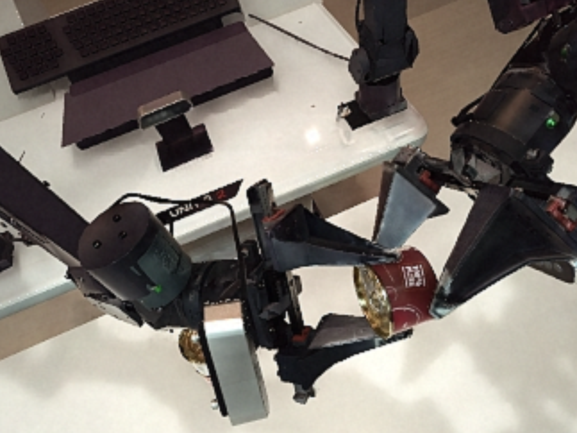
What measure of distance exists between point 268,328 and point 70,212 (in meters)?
0.19

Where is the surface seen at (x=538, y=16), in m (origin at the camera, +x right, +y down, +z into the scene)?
(0.154, -0.122, 0.307)

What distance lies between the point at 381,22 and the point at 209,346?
0.47 meters

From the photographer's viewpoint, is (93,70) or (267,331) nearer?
(267,331)

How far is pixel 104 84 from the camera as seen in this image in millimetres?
894

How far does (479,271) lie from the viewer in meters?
0.29

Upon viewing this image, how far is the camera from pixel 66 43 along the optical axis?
0.91m

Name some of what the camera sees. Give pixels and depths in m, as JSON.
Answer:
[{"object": "dark purple slab", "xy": [170, 70], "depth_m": 0.870}, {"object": "red can", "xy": [388, 310], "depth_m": 0.305}]

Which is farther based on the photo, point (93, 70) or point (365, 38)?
point (93, 70)

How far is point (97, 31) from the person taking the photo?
91.2 centimetres

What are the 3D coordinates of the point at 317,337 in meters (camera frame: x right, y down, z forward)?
(0.021, 0.088, 0.362)

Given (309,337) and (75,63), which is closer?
(309,337)

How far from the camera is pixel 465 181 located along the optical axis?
1.070 ft

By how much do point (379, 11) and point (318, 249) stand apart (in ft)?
1.24

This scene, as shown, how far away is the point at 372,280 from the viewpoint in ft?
1.08

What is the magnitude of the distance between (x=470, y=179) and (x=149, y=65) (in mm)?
730

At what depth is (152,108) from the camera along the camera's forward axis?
66.9 centimetres

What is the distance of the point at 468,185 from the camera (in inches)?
12.91
